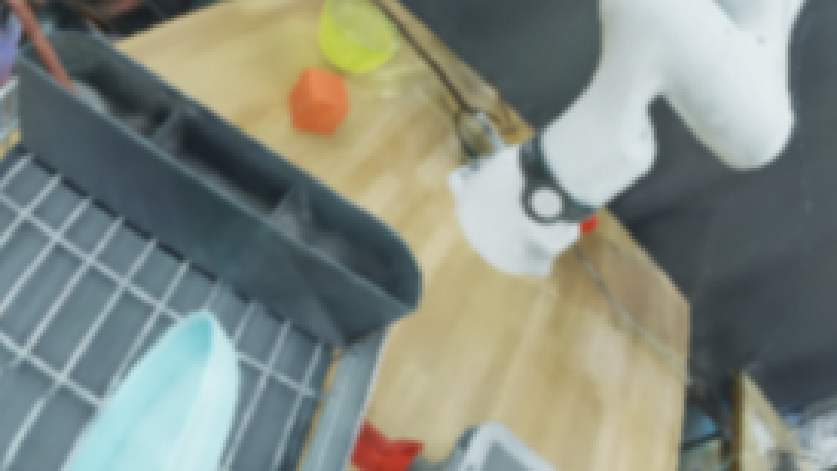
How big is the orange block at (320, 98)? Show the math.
Actual size ≈ 6.6 cm
Edge pixels: (312, 131), (326, 74)
Size in the image = √((326 − 312)² + (131 − 74)²) = 59 px
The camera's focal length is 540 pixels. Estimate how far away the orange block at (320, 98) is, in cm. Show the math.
Depth = focal length × actual size / size in the image = 540 × 6.6 / 59 = 60.4 cm
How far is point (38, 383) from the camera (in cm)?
29.4
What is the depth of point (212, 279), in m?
0.40
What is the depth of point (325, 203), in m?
0.36
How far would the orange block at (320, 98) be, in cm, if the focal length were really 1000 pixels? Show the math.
Depth = focal length × actual size / size in the image = 1000 × 6.6 / 59 = 111.9 cm
